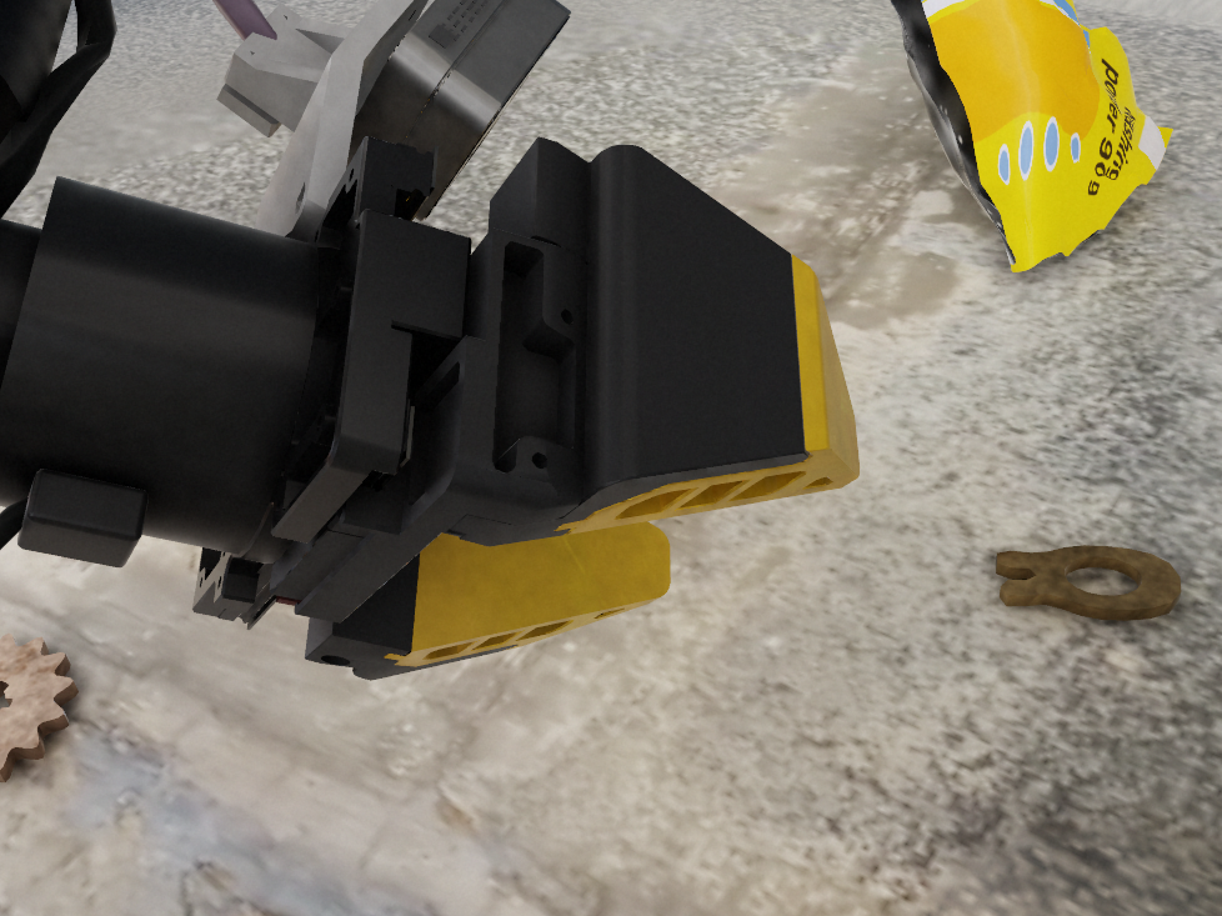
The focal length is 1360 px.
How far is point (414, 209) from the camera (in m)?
0.22
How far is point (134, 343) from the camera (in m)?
0.21
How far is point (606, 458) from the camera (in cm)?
19.3
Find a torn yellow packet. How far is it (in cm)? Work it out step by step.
Position in the image: (1028, 134)
Endpoints: (934, 132), (1110, 30)
Size in pixels = √((1110 − 934)² + (132 − 30)²) = 203 px
Physical size ≈ 8.0 cm
Distance from the camera = focal length × physical size ÷ size in pixels = 1360 × 8.0 ÷ 203 = 53.6 cm
